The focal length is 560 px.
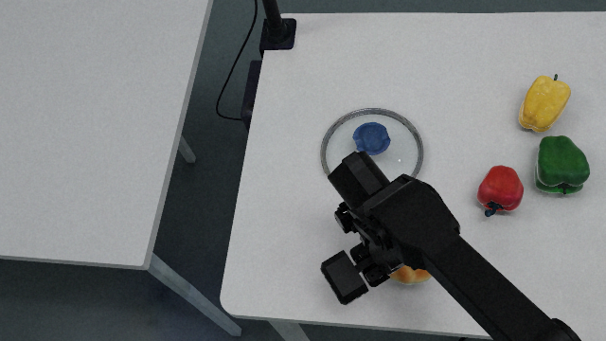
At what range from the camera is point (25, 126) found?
1.076 meters

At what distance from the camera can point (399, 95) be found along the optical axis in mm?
997

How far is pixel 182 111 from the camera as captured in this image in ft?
3.446

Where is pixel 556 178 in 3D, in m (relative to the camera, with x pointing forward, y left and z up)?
(0.820, -0.372, -0.012)

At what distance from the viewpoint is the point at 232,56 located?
80.78 inches

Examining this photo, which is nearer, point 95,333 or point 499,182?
point 499,182

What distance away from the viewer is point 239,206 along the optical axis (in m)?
0.940

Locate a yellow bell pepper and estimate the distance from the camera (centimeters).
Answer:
[552, 105], 88.5 centimeters

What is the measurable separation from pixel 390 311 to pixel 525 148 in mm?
351

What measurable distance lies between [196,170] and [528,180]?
1197 millimetres

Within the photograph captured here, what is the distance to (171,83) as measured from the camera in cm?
107.6

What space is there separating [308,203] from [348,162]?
0.301 metres

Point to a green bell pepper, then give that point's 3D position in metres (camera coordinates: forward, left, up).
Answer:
(564, 174), at (0.818, -0.383, -0.006)

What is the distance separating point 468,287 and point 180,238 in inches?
53.99

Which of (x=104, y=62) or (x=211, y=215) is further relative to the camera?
(x=211, y=215)

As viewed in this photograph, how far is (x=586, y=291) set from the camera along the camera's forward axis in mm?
806

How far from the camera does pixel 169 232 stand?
5.792ft

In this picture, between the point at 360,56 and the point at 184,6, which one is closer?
the point at 360,56

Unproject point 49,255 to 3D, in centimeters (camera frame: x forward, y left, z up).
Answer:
(94.5, 42.8, -14.3)

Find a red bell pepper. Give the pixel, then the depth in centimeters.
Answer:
[505, 188], 82.5 centimeters
